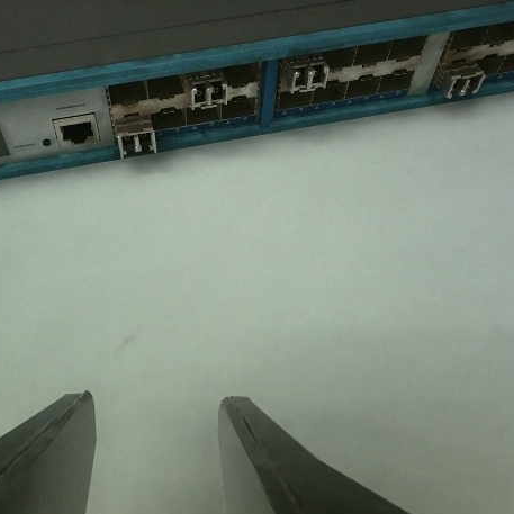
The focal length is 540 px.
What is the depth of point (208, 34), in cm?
19.9
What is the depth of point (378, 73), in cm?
21.8
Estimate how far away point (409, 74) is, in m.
0.23
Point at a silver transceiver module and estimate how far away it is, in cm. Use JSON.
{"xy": [136, 131], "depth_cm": 20.5}
